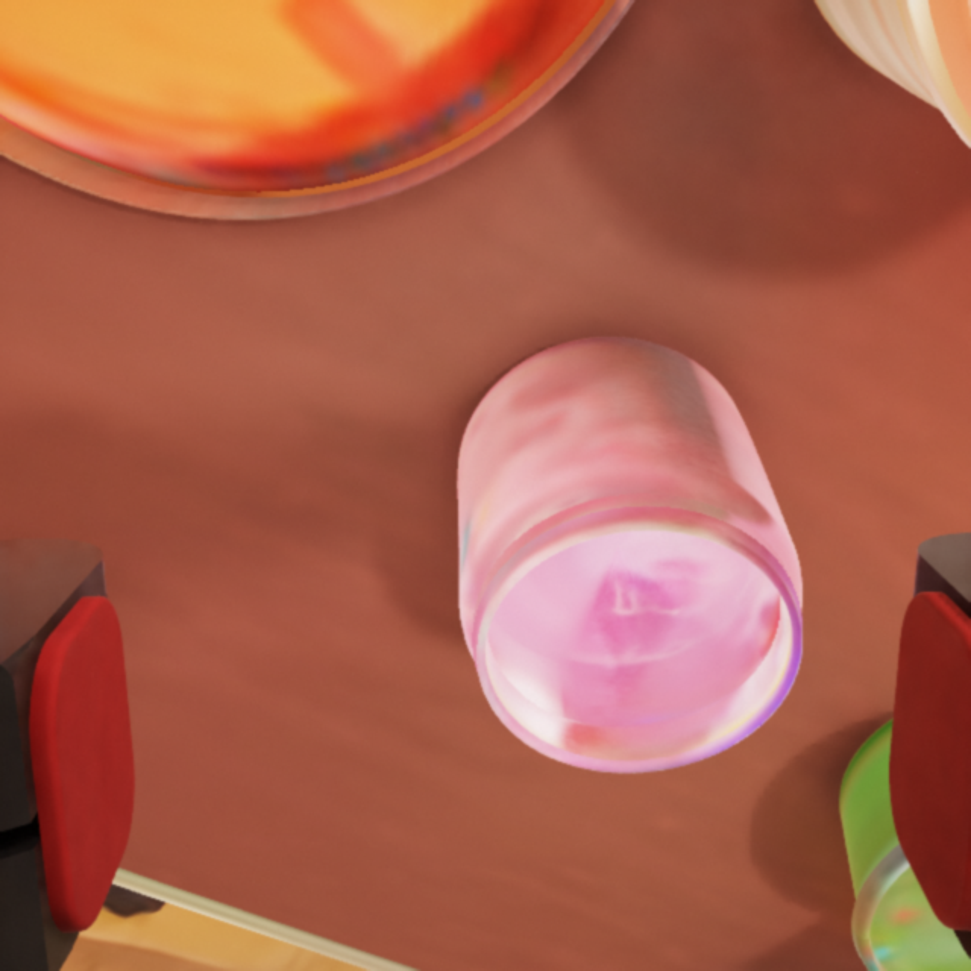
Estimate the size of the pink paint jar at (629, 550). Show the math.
Real size: about 12.0 cm
Edges: (626, 338), (634, 771)
Size in the image = sqrt((634 - 626)^2 + (771 - 338)^2) = 433 px
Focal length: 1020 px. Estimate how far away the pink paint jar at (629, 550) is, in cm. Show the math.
Depth = focal length * real size / size in the image = 1020 * 12.0 / 433 = 28.3 cm
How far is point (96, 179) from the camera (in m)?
0.273
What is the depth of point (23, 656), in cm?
10.2
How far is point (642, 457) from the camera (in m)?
0.242
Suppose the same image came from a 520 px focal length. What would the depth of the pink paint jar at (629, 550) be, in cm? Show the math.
Depth = focal length * real size / size in the image = 520 * 12.0 / 433 = 14.4 cm
